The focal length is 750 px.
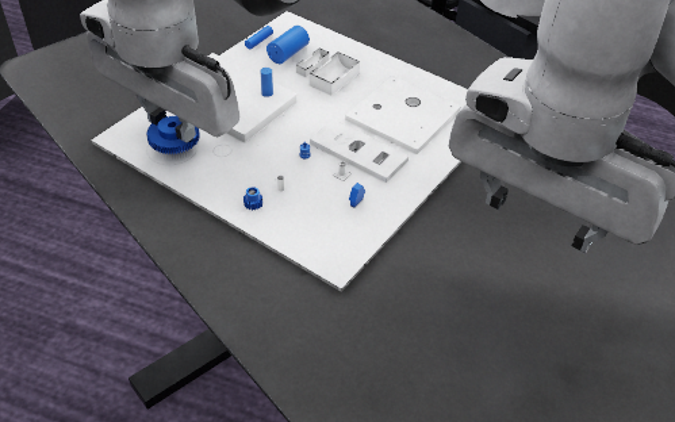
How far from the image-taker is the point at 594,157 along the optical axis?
0.61 metres

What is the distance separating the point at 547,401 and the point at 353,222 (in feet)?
0.93

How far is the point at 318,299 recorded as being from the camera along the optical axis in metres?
0.78

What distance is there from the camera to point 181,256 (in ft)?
2.69

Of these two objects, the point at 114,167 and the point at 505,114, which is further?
the point at 114,167

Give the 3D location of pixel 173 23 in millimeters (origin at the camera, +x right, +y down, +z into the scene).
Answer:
(-167, -191, 763)

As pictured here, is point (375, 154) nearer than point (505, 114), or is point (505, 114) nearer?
point (505, 114)

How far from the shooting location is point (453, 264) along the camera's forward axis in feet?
2.69

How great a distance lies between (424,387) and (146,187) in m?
0.41

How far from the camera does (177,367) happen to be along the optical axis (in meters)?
1.55

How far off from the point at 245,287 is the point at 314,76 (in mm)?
345

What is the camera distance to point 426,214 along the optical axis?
34.28 inches

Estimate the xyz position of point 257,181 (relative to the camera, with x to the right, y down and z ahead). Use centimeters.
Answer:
(-9.5, -3.5, 89.1)

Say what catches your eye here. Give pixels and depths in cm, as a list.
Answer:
- large blue disc gear (171, 142): 89.7 cm
- large blue battery cylinder (286, 42): 104.0 cm

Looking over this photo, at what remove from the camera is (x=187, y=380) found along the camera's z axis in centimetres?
154.5

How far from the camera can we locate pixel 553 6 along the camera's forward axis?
0.54 metres

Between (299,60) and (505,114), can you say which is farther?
(299,60)

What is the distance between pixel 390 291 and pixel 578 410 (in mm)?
218
